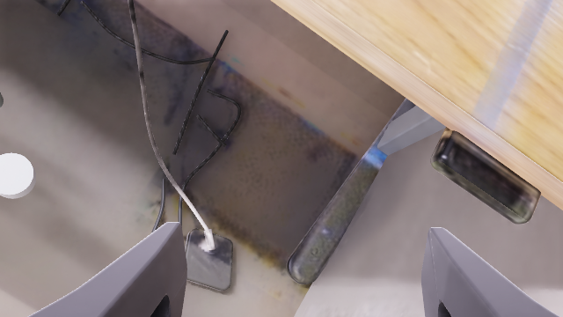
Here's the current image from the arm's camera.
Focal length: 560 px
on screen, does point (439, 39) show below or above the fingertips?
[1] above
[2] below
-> [1] above
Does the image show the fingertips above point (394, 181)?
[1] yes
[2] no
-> [2] no
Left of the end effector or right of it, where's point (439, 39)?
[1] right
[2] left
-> [1] right
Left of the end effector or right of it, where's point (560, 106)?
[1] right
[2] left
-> [1] right
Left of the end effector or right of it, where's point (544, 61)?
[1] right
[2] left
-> [1] right
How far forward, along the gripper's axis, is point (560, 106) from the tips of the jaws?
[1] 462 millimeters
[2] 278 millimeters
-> [2] 278 millimeters
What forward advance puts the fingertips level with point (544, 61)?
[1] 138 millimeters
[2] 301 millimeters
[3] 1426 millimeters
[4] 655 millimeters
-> [2] 301 millimeters
